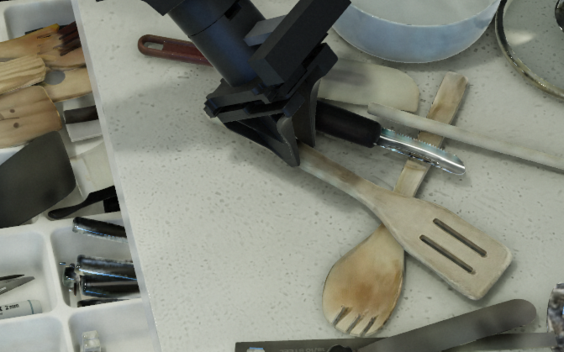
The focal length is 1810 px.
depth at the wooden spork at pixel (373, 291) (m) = 1.46
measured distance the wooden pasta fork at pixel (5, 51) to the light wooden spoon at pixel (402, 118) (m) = 0.42
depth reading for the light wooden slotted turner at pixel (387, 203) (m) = 1.49
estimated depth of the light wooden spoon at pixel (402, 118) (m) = 1.55
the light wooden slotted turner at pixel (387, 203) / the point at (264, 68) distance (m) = 0.20
